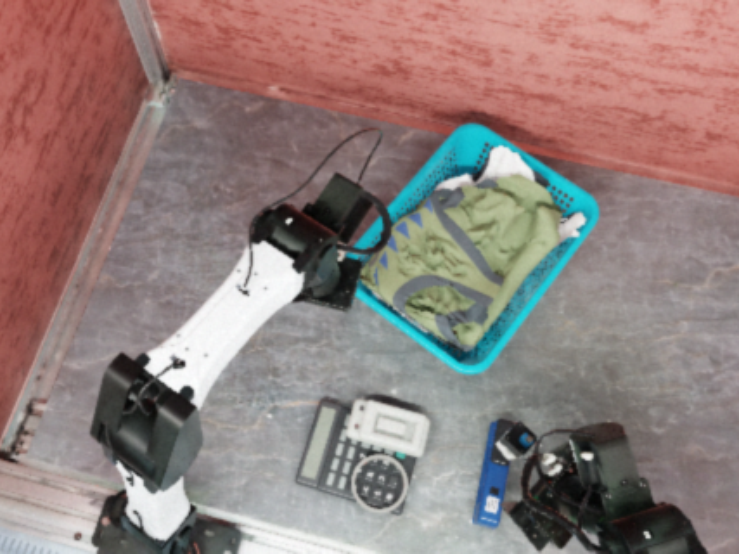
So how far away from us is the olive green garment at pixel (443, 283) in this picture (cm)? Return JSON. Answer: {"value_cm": 111.5}
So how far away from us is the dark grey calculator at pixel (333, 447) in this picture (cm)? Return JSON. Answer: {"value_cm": 110.4}
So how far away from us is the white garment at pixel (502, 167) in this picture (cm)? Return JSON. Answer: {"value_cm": 119.3}
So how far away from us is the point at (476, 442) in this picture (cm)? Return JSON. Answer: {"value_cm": 112.8}
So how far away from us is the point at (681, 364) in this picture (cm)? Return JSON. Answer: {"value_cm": 118.5}
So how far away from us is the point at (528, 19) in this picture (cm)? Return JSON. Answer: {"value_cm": 106.5}
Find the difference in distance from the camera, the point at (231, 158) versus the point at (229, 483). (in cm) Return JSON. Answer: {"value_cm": 20.5}
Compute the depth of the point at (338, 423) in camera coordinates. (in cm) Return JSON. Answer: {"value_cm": 111.8}
